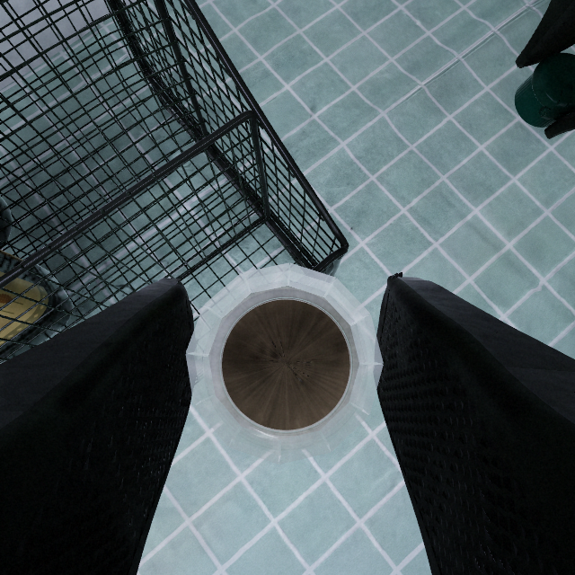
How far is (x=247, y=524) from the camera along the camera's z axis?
0.28 m

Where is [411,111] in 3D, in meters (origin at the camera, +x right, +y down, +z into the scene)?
(0.111, -0.158, 0.351)

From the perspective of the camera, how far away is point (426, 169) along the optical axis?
1.115 ft

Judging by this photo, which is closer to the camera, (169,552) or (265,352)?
(265,352)

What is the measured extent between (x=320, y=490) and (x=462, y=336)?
0.28 meters

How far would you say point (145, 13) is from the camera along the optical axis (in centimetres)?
37.1

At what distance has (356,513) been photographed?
28.1 cm

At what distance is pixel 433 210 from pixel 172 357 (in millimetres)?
314

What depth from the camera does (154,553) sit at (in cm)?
27.5

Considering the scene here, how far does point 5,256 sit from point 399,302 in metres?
0.25

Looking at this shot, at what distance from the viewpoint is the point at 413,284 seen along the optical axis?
63 millimetres

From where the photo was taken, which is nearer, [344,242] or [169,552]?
[344,242]

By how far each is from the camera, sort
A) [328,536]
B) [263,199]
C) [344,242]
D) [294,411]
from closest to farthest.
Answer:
[294,411]
[344,242]
[263,199]
[328,536]

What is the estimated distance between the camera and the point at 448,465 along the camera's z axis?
0.05m

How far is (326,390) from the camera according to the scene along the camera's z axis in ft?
0.29

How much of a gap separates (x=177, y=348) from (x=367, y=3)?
1.425 feet

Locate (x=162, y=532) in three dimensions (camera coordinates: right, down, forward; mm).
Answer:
(-89, 174, 277)
